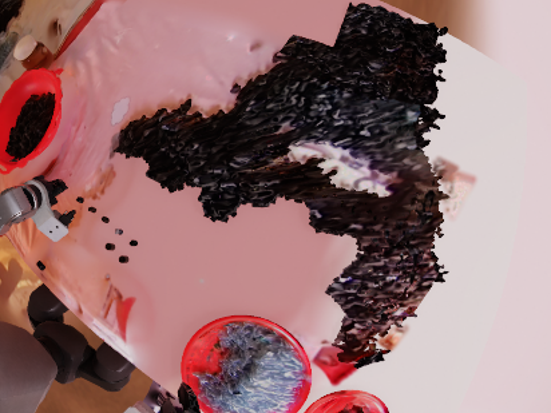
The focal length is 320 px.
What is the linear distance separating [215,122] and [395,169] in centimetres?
34.5

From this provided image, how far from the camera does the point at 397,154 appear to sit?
22.38 inches

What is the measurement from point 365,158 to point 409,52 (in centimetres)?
25.9

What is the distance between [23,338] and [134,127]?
18.90 inches

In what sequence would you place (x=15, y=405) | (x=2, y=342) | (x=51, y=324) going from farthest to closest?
(x=51, y=324)
(x=2, y=342)
(x=15, y=405)

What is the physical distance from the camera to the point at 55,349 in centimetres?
53.5

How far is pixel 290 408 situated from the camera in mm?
504

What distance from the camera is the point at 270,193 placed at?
21.55 inches

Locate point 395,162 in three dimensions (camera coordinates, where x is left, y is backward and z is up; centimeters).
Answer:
(-22.2, -56.7, 7.9)

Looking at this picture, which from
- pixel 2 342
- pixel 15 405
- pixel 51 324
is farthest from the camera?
pixel 51 324

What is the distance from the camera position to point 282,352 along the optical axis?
0.511 meters

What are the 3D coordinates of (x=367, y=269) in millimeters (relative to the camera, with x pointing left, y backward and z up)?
(-153, -523, -107)

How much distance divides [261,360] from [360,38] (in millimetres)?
641

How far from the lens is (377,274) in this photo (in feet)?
1.713

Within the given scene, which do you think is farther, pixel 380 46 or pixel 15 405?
pixel 380 46

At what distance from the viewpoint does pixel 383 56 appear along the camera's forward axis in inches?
22.92

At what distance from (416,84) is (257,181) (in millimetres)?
379

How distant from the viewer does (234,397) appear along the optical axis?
0.502 meters

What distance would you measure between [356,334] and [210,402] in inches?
11.42

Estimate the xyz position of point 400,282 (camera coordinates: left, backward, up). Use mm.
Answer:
(-216, -523, -135)

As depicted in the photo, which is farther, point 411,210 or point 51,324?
point 51,324

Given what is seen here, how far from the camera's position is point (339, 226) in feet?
1.751
